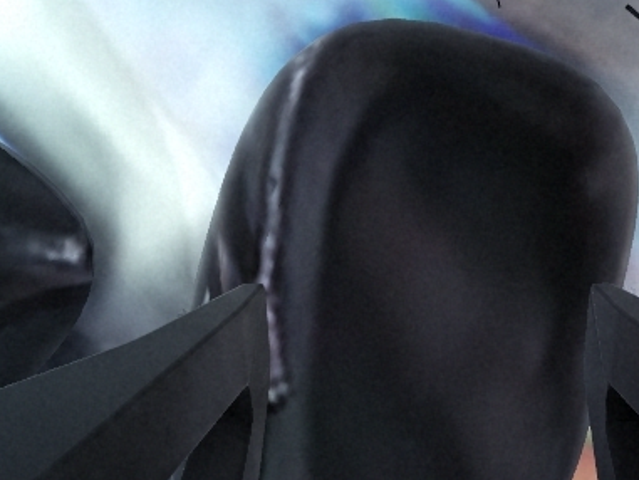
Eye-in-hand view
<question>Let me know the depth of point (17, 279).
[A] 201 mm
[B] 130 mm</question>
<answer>[A]</answer>
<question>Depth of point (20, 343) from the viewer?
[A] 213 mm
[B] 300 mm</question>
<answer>[A]</answer>
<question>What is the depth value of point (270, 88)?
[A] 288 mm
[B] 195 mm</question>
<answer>[B]</answer>
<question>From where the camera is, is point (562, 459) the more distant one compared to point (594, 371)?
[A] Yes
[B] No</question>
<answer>[A]</answer>
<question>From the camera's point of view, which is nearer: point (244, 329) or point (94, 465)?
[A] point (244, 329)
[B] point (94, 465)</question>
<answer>[B]</answer>
